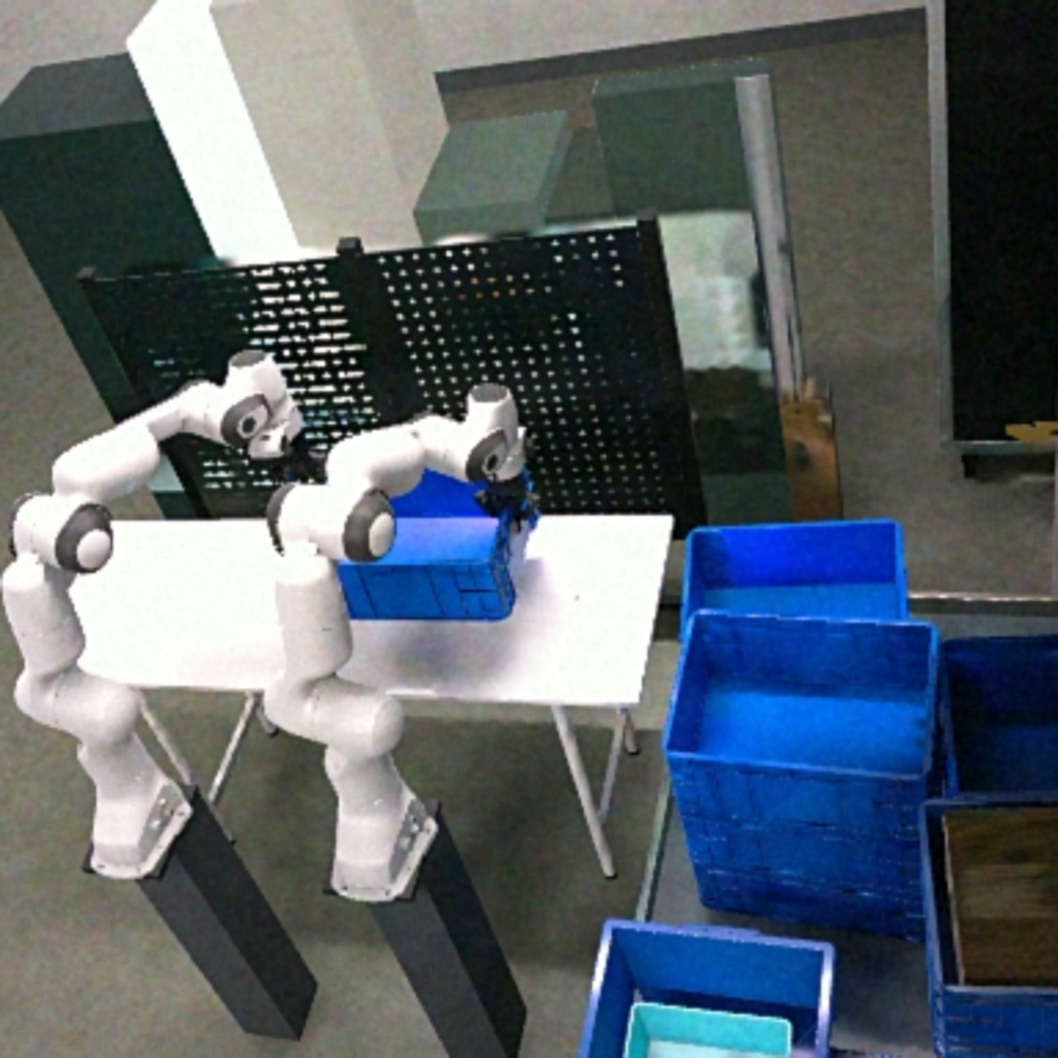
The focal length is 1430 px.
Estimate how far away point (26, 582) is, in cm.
237.0
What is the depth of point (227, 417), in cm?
257.8
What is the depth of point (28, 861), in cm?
383.0
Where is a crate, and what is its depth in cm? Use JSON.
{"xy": [869, 684], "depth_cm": 251.7}
